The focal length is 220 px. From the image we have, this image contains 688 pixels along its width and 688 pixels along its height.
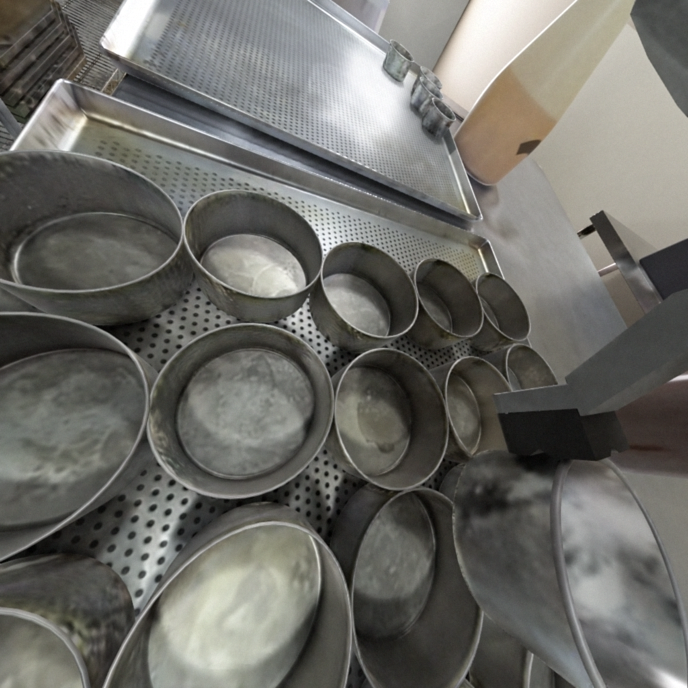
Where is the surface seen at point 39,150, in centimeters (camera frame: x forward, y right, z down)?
(8.5, -11.6, -7.4)

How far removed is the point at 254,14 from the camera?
0.241 m

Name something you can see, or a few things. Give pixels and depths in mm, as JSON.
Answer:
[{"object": "spray bottle", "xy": [519, 97], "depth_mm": 261}, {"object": "round metal container", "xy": [225, 242], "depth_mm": 133}, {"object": "wire rack", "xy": [109, 86], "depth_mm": 965}]

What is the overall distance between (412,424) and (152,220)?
18.6cm

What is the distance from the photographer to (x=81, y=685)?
0.065m

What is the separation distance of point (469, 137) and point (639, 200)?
161.8 centimetres

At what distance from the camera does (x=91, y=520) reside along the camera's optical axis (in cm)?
7.8

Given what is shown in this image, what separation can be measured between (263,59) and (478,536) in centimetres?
37.8

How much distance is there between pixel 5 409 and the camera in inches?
3.05

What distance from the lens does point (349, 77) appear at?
28.0 centimetres

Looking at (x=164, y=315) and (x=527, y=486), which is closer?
(x=527, y=486)

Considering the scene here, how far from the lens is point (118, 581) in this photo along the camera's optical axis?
73 millimetres

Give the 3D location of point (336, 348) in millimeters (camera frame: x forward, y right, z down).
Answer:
(140, -5, 3)

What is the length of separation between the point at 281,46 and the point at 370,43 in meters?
0.219

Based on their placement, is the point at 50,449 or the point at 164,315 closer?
the point at 50,449

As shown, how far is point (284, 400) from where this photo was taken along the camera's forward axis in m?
0.115

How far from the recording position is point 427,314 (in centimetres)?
14.3
